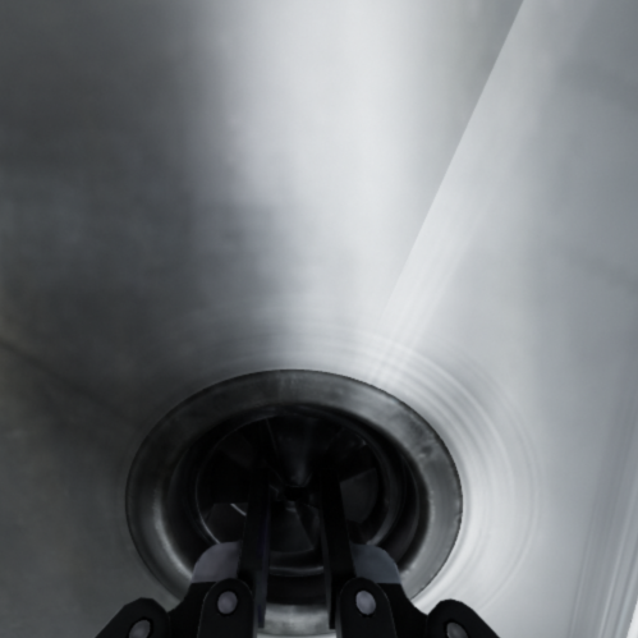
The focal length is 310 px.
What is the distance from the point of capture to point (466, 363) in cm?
9.3

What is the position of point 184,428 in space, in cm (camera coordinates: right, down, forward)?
(-4.2, 3.4, 9.4)

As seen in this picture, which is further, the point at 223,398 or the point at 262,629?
the point at 262,629

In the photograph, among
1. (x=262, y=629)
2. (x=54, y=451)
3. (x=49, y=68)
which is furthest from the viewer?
(x=262, y=629)

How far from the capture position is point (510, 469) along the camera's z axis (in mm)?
105

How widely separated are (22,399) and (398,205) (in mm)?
121

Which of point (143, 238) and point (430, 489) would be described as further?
point (430, 489)

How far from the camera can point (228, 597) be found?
0.074 meters

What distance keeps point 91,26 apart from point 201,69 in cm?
2.4

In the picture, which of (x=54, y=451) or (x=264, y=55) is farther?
(x=54, y=451)

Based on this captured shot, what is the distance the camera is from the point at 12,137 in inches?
2.47

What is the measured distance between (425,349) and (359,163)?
0.174 feet

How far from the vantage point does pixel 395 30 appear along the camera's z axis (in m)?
0.064

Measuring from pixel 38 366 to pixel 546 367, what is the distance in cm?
14.4

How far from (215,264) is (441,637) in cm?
9.8

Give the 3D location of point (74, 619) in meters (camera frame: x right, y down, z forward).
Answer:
(-0.094, 0.114, 0.116)

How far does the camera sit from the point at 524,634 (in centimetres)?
12.7

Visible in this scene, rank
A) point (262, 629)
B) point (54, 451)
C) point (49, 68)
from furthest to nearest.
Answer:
point (262, 629) → point (54, 451) → point (49, 68)

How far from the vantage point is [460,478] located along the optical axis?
108mm

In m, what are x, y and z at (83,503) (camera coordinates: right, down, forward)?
(-0.080, 0.061, 0.100)

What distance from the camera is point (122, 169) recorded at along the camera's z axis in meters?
0.068

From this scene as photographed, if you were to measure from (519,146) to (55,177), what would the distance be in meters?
0.110

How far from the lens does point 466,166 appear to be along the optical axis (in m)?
0.075
